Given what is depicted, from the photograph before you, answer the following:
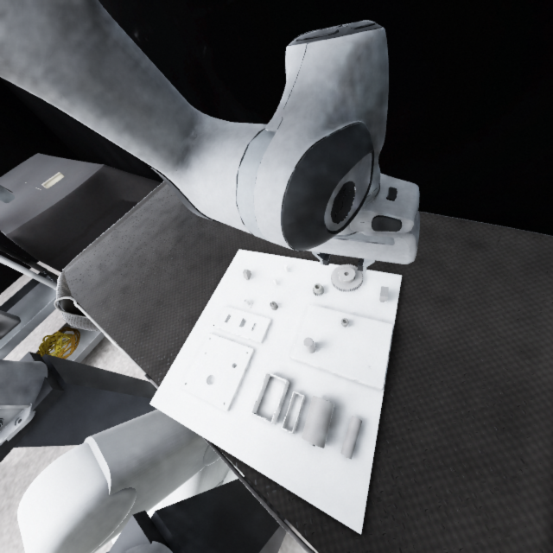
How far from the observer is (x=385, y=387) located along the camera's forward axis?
14.07 inches

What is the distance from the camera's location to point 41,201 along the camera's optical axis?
1.271 metres

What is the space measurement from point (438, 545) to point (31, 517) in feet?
1.943

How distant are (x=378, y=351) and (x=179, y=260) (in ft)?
1.804

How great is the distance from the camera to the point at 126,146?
6.51 inches

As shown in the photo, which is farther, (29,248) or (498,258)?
(29,248)

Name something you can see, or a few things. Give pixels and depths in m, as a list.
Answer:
- grey thin rod [356, 422]: 0.324 m
- grey large cylinder [318, 431]: 0.316 m
- large grey gear [346, 282]: 0.454 m
- white task board [225, 357]: 0.438 m

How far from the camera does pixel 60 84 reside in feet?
0.393

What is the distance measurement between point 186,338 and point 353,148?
1.575 feet

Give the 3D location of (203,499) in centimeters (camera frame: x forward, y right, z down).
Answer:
(44.0, -14.0, 42.8)

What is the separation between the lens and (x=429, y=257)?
45.8cm

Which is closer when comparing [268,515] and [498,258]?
[498,258]

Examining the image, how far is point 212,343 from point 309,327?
0.197 m

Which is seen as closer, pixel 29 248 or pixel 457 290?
pixel 457 290

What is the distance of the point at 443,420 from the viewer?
0.319 m

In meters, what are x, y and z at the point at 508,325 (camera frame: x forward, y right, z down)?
(0.361, 0.365, 0.077)

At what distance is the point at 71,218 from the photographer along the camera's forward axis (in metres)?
1.276

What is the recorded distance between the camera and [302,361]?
1.307ft
